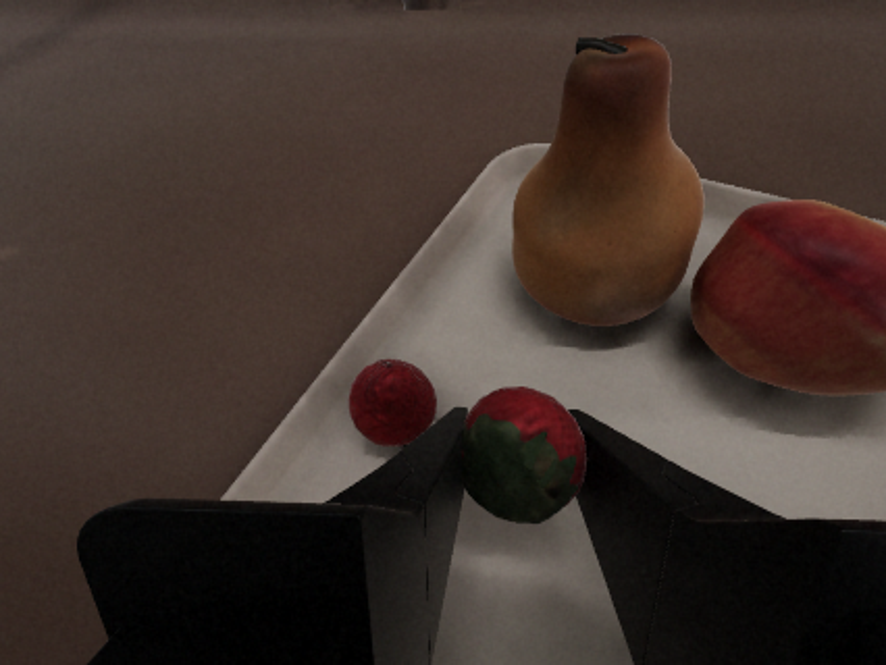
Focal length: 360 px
Question: Across, is the strawberry near (512, 454) bigger than 70 mm? Return JSON.
Answer: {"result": false}

Question: Along the viewing direction, how far away is the strawberry near (512, 454) (millimetres)? Return JSON.
Answer: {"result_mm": 78}

Question: Before I do anything, I need to know how wide the orange pear is. [millimetres] Return JSON.
Answer: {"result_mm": 58}

